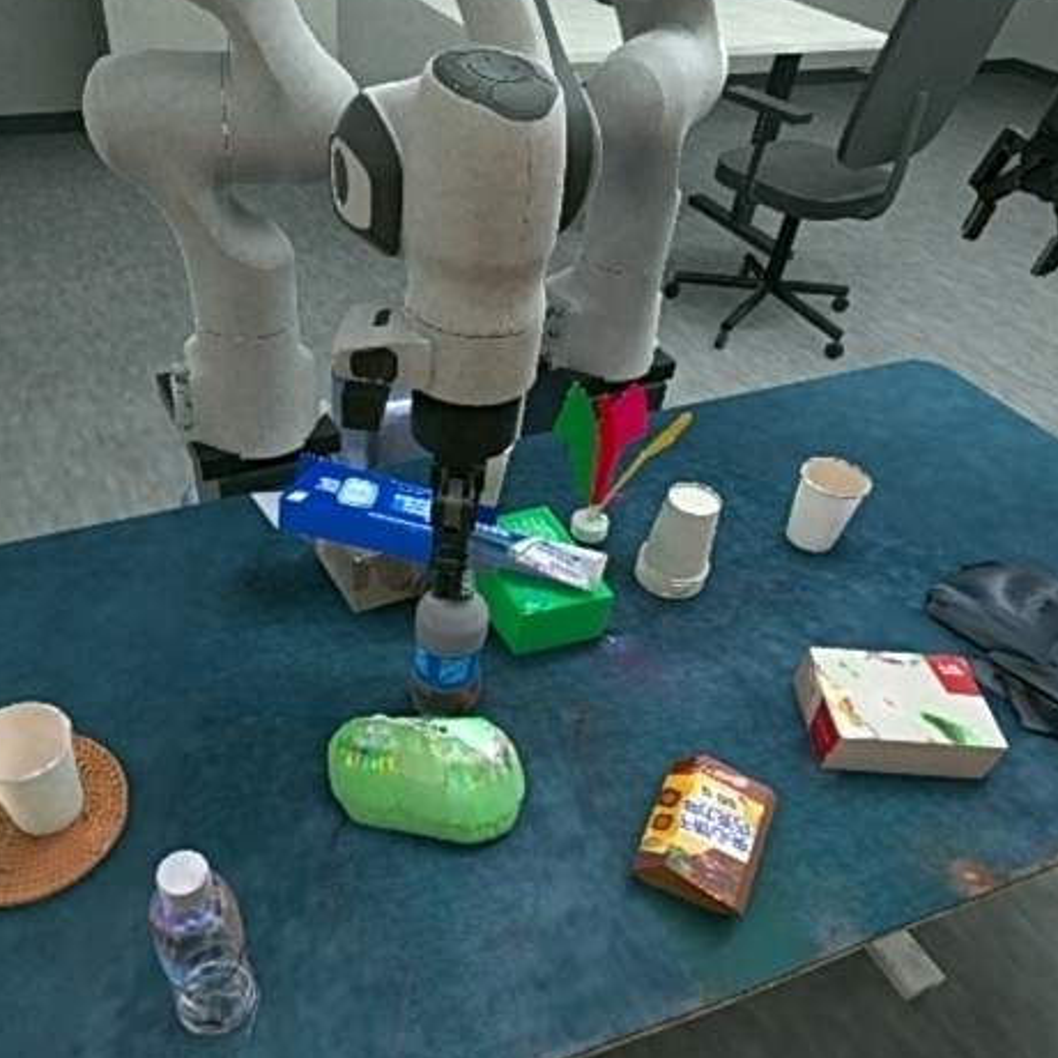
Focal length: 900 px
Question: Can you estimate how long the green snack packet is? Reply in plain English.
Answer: Somewhere around 0.157 meters.

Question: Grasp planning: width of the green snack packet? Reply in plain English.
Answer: Close to 0.100 meters.

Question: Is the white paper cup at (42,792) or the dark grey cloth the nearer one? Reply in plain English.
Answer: Looks like the white paper cup.

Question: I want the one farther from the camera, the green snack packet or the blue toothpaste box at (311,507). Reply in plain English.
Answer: That's the blue toothpaste box.

